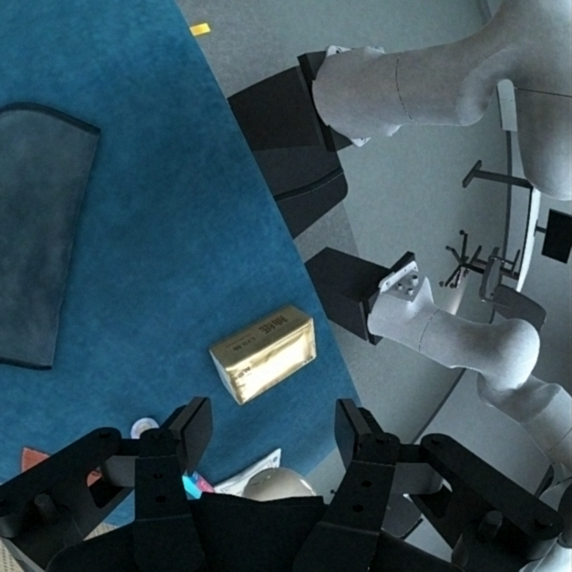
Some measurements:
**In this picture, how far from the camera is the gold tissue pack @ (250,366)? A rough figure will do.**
Maybe 39 centimeters.

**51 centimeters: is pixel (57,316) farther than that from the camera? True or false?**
false

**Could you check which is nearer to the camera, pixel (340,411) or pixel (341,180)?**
The closer one is pixel (340,411).

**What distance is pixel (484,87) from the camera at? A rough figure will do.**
Pixel (484,87) sits about 20 centimeters away.

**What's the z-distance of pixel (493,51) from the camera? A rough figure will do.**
15 centimeters, roughly.

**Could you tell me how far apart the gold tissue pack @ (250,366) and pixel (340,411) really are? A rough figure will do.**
Looks like 30 centimeters.

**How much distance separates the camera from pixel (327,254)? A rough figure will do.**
Roughly 83 centimeters from the viewpoint.

